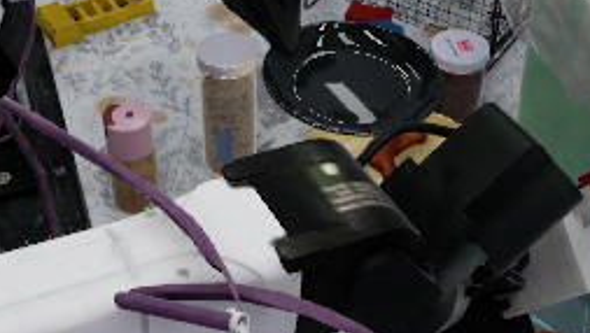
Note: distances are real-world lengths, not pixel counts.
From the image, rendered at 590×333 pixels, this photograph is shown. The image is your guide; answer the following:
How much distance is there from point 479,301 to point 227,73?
1.416 feet

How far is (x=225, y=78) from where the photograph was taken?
95.8cm

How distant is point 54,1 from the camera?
1287 mm

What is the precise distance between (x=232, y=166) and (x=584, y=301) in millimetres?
560

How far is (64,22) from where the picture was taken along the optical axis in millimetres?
1211

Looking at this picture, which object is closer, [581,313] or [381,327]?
[381,327]

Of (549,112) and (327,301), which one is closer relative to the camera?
(327,301)

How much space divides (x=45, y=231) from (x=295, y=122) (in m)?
0.296

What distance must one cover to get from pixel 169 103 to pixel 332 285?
2.412ft

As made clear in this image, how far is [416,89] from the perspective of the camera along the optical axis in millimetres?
875

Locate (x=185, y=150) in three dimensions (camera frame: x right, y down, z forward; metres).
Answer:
(-0.117, -0.017, 1.085)

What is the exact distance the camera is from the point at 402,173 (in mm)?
499

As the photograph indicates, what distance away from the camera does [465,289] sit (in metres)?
0.537

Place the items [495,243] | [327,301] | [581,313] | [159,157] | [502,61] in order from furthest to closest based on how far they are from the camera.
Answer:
[502,61] → [159,157] → [581,313] → [495,243] → [327,301]

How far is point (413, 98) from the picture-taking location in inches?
34.11

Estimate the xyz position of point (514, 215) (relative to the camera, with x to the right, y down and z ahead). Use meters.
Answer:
(0.103, 0.023, 0.489)

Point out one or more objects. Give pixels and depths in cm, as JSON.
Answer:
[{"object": "tall seasoning jar", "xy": [220, 101], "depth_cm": 98.0}, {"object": "black plate", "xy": [376, 75], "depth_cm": 88.5}, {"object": "yellow toy", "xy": [52, 17], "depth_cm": 121.8}]

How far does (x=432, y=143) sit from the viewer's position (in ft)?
3.569
